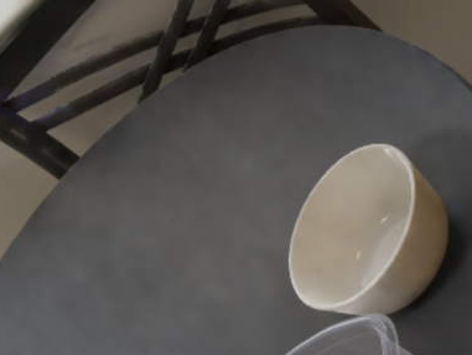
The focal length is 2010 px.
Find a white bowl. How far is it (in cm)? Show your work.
Pixel: (372, 215)
Edges: (304, 302), (425, 180)
Span in pixels = √((425 - 304)² + (302 - 180)²) = 172 px
Real span ≈ 15.6 cm
Distance from the camera = focal length × real span / span in pixels = 2010 × 15.6 / 172 = 182.3 cm
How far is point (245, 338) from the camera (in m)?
2.024
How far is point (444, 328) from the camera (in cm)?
179.0
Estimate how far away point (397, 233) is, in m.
1.875
